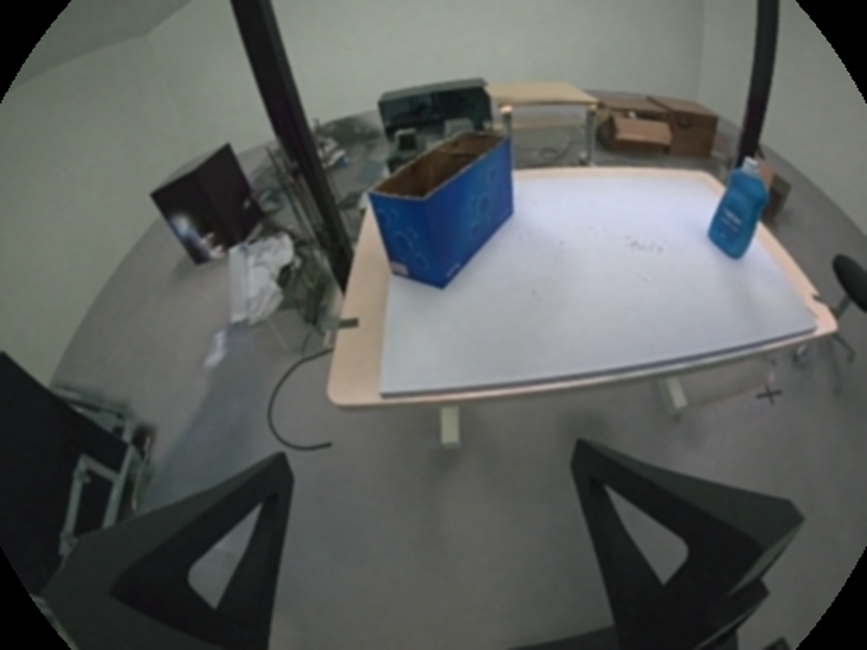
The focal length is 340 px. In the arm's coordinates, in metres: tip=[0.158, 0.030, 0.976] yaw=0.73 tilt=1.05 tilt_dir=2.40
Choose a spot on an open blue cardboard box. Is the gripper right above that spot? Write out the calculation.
Open blue cardboard box: pixel (415, 202)
Spot straight below the gripper: (487, 543)
Error right in the image ≈ -0.020 m
Error up in the image ≈ 0.342 m
Image right, in the arm's axes = (cos(yaw), sin(yaw)) = (cos(0.73), sin(0.73)) = (0.745, 0.667)
Image up, in the arm's axes = (-sin(yaw), cos(yaw)) = (-0.667, 0.745)
Move = error right × image right + error up × image up = -0.020 × (0.745, 0.667) + 0.342 × (-0.667, 0.745) = (-0.243, 0.241) m
Target = tip + move = (0.158, 0.030) + (-0.243, 0.241) = (-0.085, 0.271) m
Distance to move = √((-0.243)² + 0.241²) = 0.342 m
Lined up (within 0.02 m)? 0.342 ≥ 0.02, so no
